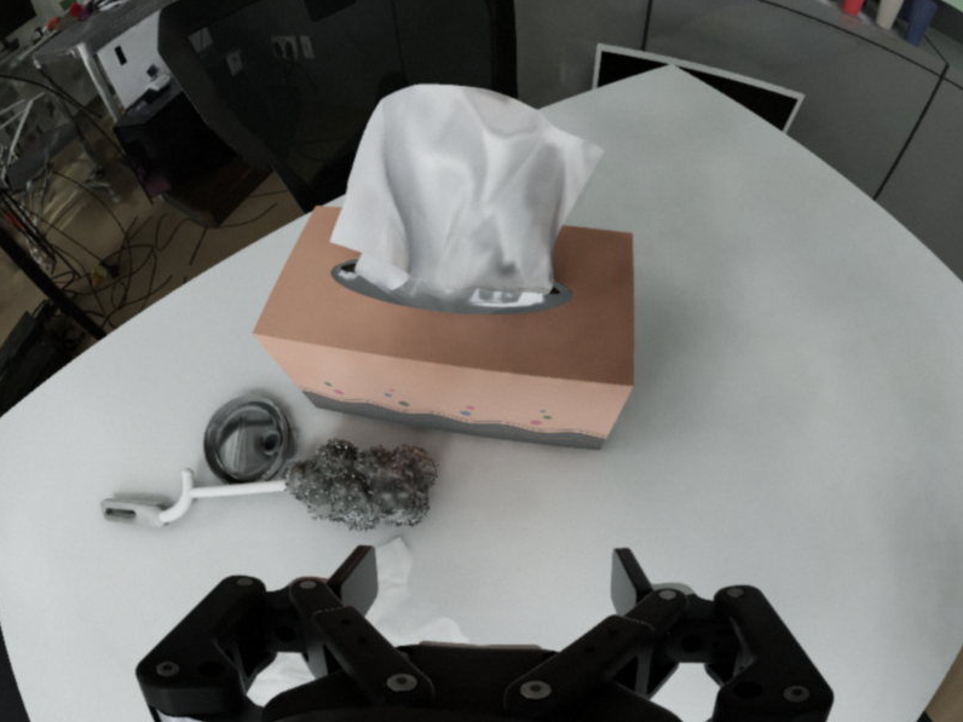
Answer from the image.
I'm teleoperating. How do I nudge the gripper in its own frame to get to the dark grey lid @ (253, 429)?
214 millimeters to the left, 13 millimeters up and 181 millimeters forward, gripper frame.
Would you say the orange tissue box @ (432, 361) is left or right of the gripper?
Easy: left.
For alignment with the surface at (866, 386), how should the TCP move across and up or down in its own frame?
To center the surface at (866, 386) on the tool axis, the gripper moves 352 millimeters to the right and 40 millimeters up.
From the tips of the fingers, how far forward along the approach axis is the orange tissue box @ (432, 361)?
The orange tissue box @ (432, 361): 87 millimeters.
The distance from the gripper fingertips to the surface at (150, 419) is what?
My estimate: 391 millimeters.
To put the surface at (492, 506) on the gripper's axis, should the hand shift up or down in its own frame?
In the gripper frame, the vertical direction toward the surface at (492, 506) is down.
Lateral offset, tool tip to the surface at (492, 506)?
From here, 10 millimeters to the left.
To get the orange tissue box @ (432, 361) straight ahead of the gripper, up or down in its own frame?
In the tool frame, the vertical direction toward the orange tissue box @ (432, 361) is up.
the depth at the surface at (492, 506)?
About 326 millimeters from the camera.
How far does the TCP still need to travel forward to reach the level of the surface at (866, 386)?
Estimated 206 millimeters.
